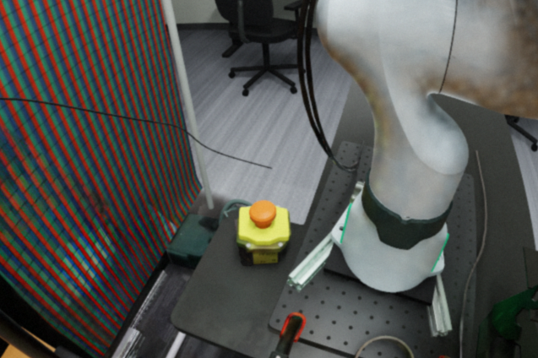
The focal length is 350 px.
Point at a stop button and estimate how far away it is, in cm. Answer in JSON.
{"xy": [269, 234], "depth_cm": 52.5}
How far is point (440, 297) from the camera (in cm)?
44.1
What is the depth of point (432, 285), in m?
0.451
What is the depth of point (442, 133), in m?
0.297
